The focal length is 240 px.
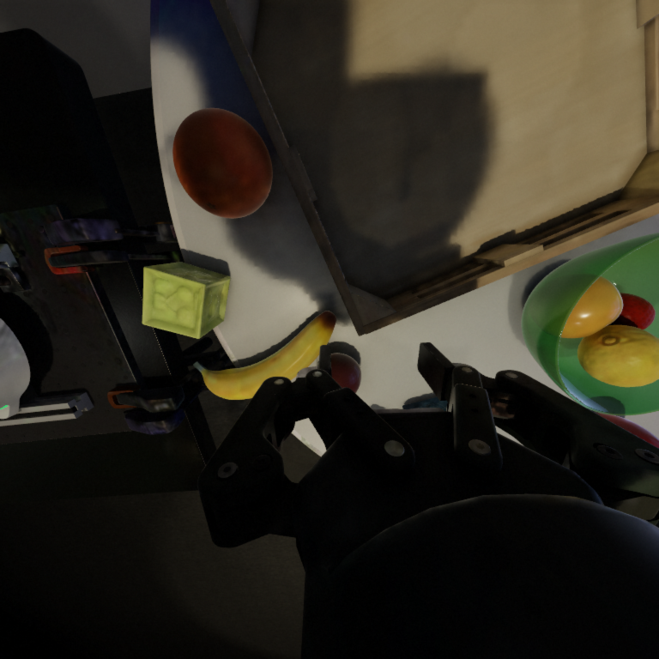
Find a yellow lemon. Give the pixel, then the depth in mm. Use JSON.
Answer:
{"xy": [624, 360], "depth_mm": 196}

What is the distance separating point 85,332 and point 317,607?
16.49 inches

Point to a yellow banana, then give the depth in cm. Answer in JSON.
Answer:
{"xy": [222, 380], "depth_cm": 26.6}

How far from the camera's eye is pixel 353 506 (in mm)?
62

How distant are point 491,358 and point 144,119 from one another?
164.4 cm

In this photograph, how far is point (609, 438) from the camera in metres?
0.08

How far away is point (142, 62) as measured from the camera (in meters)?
0.92

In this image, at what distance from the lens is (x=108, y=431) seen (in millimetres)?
365

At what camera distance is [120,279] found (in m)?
0.30

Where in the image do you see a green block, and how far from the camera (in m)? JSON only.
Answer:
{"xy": [197, 291], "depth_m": 0.211}

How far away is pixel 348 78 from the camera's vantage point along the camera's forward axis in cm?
19.6

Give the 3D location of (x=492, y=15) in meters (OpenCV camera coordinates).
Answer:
(0.124, -0.239, 0.182)

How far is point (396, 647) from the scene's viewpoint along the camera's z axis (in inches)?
1.14

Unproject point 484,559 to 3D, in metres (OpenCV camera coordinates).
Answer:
(0.020, 0.030, 0.031)

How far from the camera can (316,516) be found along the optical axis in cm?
6.0

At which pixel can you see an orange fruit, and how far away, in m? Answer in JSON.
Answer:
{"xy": [228, 187], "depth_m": 0.171}

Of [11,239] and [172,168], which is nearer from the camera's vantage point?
[172,168]

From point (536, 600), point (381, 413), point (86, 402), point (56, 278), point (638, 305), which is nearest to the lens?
point (536, 600)

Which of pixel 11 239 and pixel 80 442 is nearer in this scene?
pixel 11 239

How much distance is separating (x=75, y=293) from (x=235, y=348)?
0.699 feet

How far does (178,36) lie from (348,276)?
239 mm
